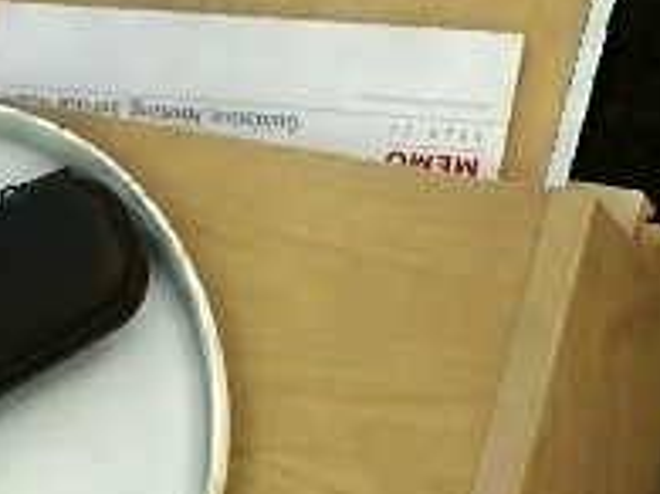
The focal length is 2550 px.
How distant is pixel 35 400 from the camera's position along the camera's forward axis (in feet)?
2.973

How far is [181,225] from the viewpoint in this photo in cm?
91.5

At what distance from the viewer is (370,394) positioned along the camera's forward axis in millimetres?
873

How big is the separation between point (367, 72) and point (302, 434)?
5.75 inches

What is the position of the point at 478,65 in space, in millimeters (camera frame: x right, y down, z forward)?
(54, -65, 927)

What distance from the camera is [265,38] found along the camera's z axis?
96.0 cm

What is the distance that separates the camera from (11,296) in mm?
878

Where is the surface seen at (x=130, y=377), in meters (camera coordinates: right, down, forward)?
(-0.070, 0.046, 0.896)

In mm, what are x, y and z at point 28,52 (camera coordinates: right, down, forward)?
(-117, -76, 995)

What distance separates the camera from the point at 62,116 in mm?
944

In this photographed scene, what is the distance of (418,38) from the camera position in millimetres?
939

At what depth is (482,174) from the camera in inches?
36.04

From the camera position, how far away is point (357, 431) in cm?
87.0
